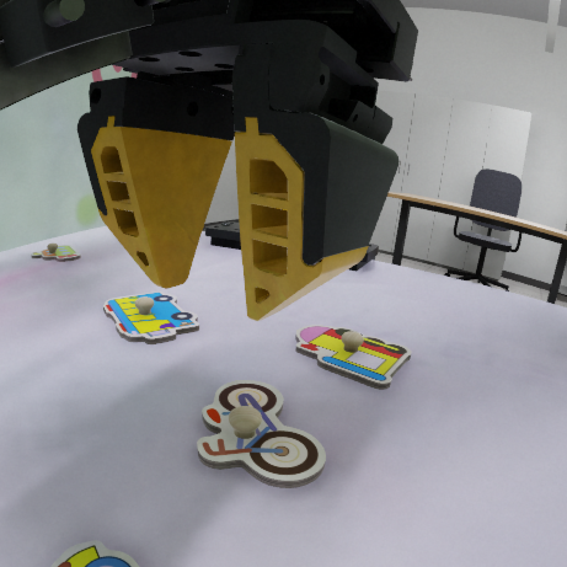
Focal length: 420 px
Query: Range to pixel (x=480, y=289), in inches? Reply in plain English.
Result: The camera sees pixel (x=480, y=289) at a depth of 17.0 inches.
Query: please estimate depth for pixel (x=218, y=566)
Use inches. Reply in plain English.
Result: Pixel (x=218, y=566) is at a depth of 3.8 inches.
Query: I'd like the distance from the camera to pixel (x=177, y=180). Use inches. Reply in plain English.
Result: In camera coordinates, pixel (x=177, y=180) has a depth of 5.8 inches.
